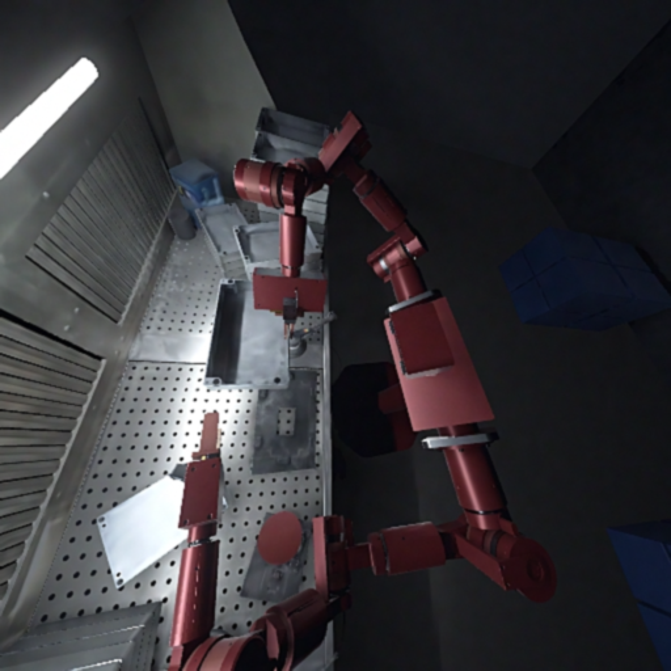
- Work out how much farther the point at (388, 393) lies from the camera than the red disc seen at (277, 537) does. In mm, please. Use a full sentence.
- The additional distance from the camera to the point at (388, 393), beyond the red disc seen at (277, 537), is 529 mm.
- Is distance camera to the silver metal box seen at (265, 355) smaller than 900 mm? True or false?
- true
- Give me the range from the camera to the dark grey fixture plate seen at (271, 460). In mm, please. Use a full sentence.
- Judging by eye, the dark grey fixture plate seen at (271, 460) is 744 mm from the camera.
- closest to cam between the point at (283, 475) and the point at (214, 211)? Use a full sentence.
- Measured from the camera, the closer of the point at (283, 475) and the point at (214, 211) is the point at (283, 475).
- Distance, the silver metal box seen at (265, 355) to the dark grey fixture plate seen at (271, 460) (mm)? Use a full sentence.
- The straight-line distance between the silver metal box seen at (265, 355) and the dark grey fixture plate seen at (271, 460) is 429 mm.
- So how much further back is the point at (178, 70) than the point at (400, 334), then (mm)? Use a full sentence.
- The additional distance from the camera to the point at (178, 70), beyond the point at (400, 334), is 421 mm.
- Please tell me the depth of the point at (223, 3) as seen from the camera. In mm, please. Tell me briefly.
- The camera depth at the point at (223, 3) is 665 mm.
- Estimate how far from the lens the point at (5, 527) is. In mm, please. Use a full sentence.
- Judging by eye, the point at (5, 527) is 463 mm from the camera.
